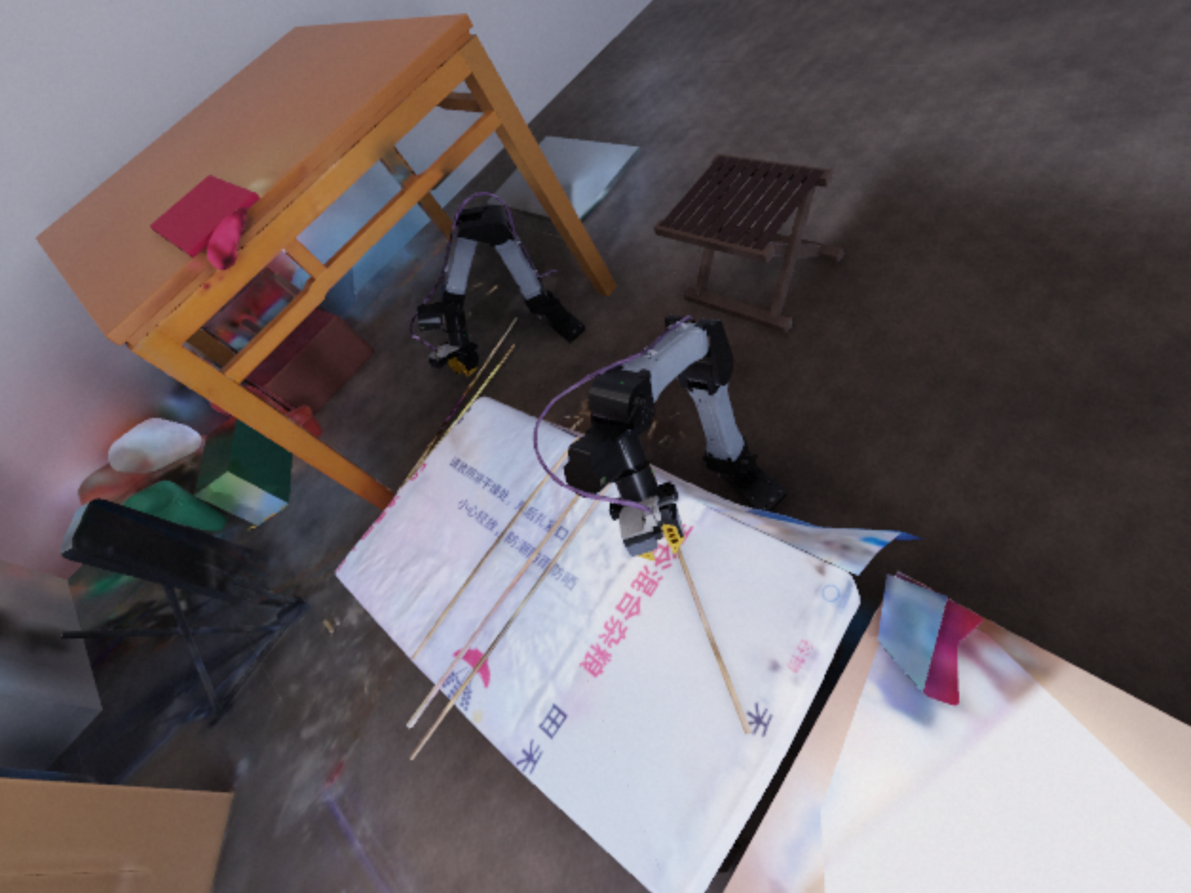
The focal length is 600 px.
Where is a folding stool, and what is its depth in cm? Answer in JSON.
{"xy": [730, 242], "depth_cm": 135.0}
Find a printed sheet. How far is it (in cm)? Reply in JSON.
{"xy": [800, 534], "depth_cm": 90.5}
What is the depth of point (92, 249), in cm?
128.9
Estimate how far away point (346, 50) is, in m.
1.414
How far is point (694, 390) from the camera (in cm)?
104.9
